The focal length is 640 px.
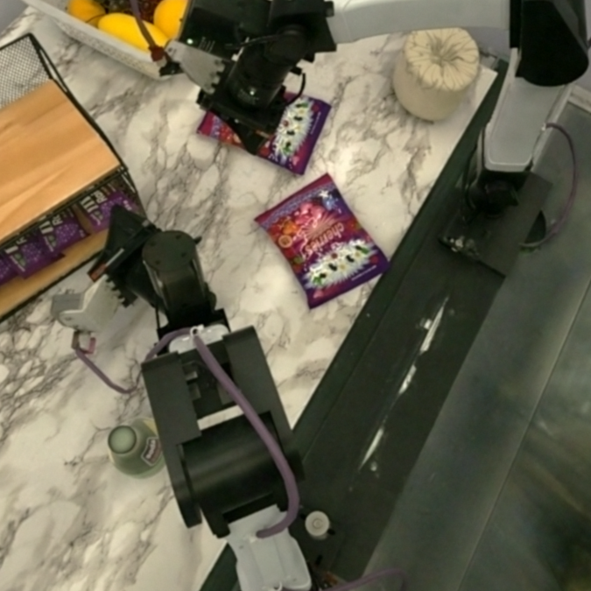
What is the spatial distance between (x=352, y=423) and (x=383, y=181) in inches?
14.42

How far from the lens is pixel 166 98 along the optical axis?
3.250ft

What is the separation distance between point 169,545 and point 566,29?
0.716 meters

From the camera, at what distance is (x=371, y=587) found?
81.3 centimetres

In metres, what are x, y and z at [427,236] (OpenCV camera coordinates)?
(0.199, -0.089, 0.949)

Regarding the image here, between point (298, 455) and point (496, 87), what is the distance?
0.824 meters

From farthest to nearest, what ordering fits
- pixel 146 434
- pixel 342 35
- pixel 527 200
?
1. pixel 527 200
2. pixel 146 434
3. pixel 342 35

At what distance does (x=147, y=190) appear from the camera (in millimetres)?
944

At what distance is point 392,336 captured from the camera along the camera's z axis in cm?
90.2

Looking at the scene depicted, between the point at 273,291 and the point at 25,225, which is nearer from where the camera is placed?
the point at 25,225

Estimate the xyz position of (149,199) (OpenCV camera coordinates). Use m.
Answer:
(-0.212, -0.142, 0.940)

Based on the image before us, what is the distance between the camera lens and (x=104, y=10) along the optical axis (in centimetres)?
99.1

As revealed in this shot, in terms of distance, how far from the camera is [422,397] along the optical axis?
34.66 inches

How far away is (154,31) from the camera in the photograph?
3.077 ft

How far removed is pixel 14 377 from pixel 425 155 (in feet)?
2.189

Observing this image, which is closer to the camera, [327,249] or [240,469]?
[240,469]

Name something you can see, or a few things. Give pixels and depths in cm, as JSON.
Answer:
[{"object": "cream cylinder", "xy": [449, 56], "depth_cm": 93.3}, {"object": "purple candy bag", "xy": [334, 253], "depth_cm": 90.5}]

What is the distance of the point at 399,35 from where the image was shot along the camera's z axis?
1057mm
